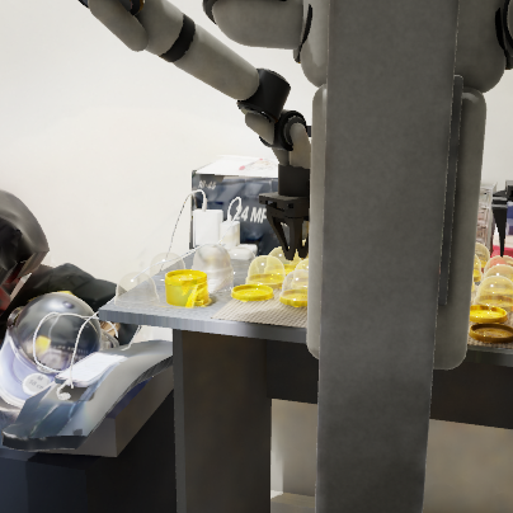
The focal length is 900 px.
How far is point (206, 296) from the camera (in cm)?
140.6
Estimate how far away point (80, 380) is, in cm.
160.7
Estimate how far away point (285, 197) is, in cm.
133.7
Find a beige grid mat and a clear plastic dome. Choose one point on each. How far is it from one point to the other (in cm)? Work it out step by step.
Beige grid mat: at (235, 307), depth ≈ 138.6 cm
Clear plastic dome: at (141, 296), depth ≈ 137.5 cm
Difference in the image plane ≈ 14.3 cm
Depth difference = 138.6 - 137.5 = 1.1 cm
Total distance = √(difference in the image plane² + depth difference²) = √(14.3² + 1.1²) = 14.3 cm
